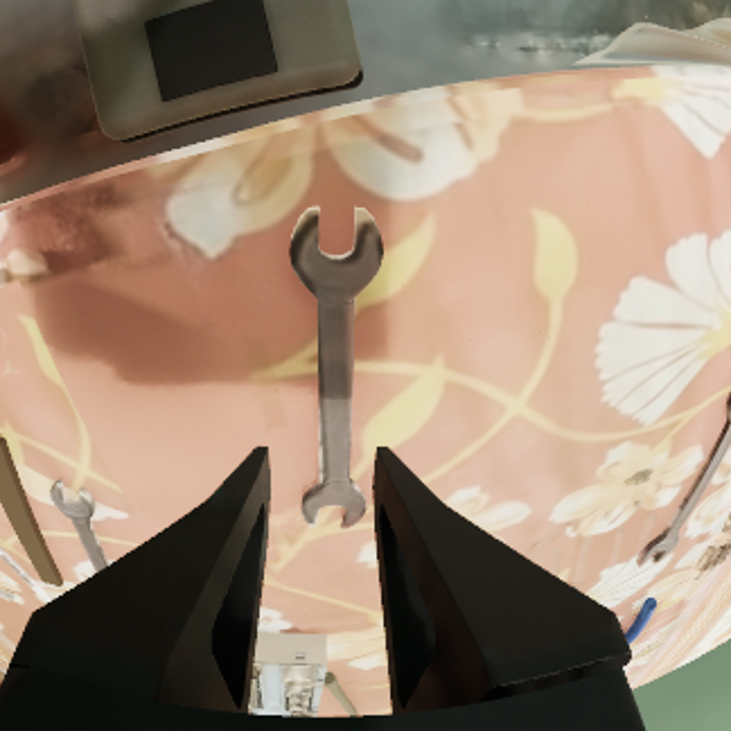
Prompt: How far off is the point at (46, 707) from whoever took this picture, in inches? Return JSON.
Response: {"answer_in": 1.2}

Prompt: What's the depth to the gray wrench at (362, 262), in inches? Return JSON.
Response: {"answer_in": 4.9}

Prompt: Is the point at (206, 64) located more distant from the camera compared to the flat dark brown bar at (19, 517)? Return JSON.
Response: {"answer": true}

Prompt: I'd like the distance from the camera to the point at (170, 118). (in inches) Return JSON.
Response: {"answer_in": 25.1}

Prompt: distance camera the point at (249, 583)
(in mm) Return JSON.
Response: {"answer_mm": 92}

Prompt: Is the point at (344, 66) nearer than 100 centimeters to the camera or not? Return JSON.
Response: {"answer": true}

